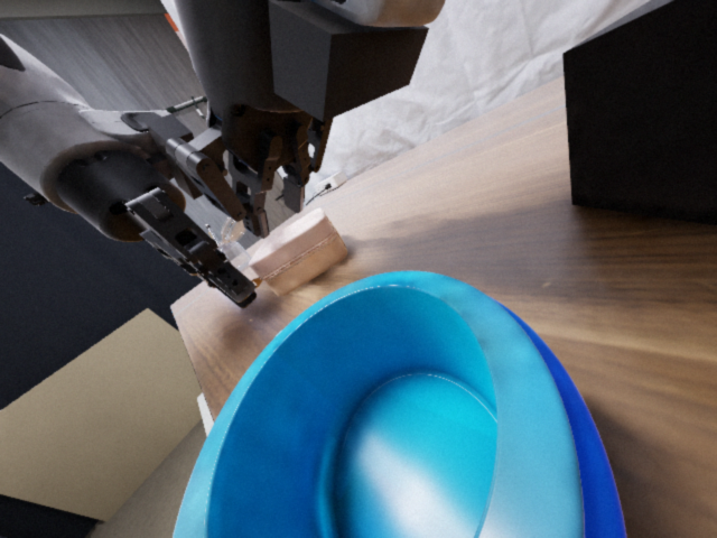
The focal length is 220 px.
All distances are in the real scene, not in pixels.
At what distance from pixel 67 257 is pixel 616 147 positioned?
2.06m

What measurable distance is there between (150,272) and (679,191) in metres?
2.02

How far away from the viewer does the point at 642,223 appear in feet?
0.32

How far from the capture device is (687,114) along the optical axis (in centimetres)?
7.5

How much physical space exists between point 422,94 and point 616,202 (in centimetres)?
62.8

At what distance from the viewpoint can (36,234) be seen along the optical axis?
114.1cm

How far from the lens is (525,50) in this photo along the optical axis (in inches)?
17.11

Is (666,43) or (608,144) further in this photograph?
(608,144)

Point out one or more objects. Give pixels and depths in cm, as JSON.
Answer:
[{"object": "white power strip box", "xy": [342, 179], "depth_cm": 87.3}, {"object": "pink square box", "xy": [289, 252], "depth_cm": 22.3}]

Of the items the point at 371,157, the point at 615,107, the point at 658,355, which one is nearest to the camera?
the point at 658,355

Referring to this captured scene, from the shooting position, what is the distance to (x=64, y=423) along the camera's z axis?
1.17m

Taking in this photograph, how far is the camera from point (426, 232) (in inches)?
7.71

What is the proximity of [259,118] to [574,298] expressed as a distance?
0.19 metres

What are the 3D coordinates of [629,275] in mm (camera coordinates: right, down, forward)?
(106, 2, 84)

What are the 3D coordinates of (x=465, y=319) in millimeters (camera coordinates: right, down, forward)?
(22, 10, 44)

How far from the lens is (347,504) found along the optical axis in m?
0.07

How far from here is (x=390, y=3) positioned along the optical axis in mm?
68
